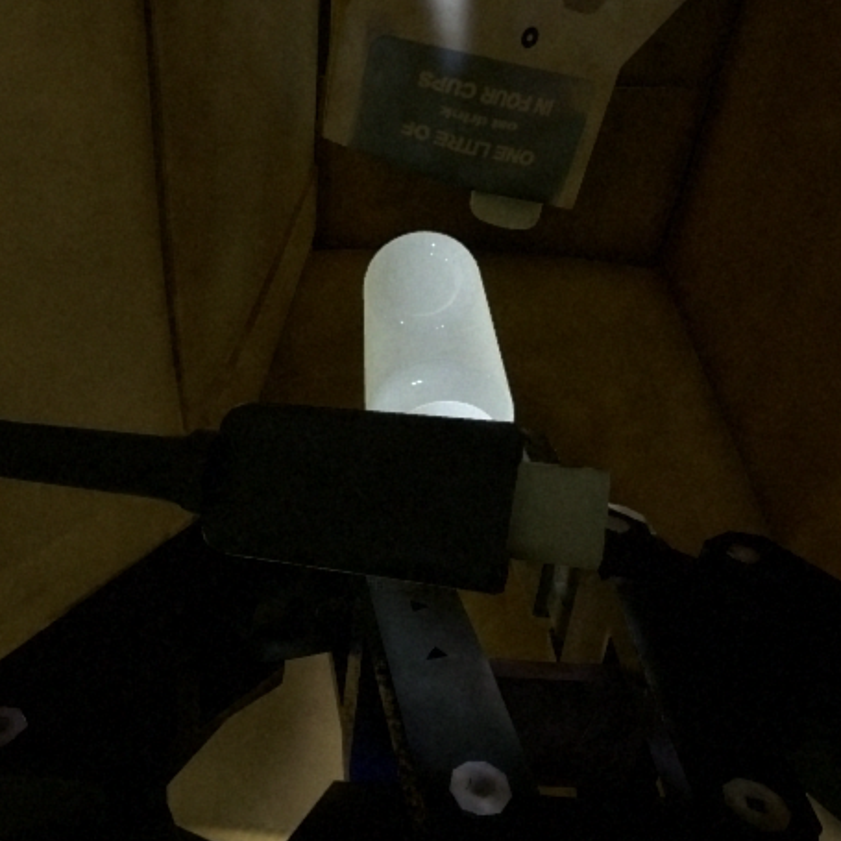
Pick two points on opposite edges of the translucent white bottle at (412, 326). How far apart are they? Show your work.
Actual size ~ 3.3 cm
Edges: (364, 326), (493, 326)
Size in pixels = 493 - 364 = 129 px
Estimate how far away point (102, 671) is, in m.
0.090
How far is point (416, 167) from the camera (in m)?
0.272
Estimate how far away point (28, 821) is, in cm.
7.8
